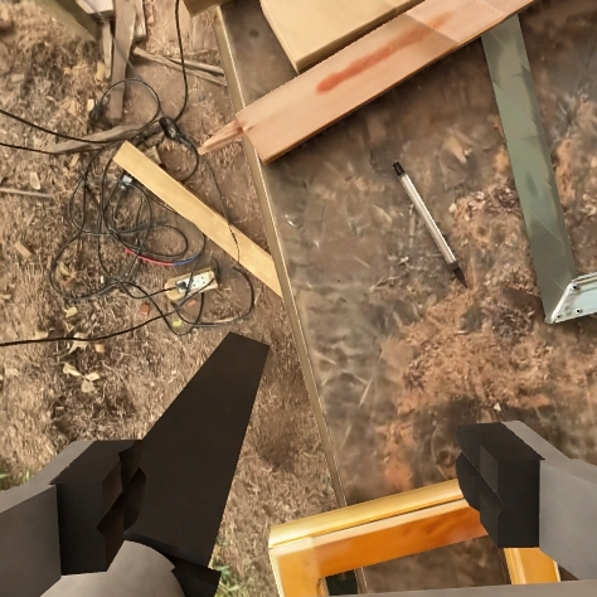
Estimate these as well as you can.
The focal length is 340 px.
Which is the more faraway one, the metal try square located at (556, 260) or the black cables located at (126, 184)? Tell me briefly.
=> The black cables.
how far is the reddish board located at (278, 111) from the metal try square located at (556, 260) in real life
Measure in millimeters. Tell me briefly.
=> approx 312 millimeters
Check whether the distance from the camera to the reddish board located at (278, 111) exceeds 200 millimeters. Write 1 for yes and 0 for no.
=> 1
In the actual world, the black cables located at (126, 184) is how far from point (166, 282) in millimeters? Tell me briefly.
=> roughly 347 millimeters
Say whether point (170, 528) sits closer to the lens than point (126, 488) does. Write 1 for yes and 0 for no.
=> 0
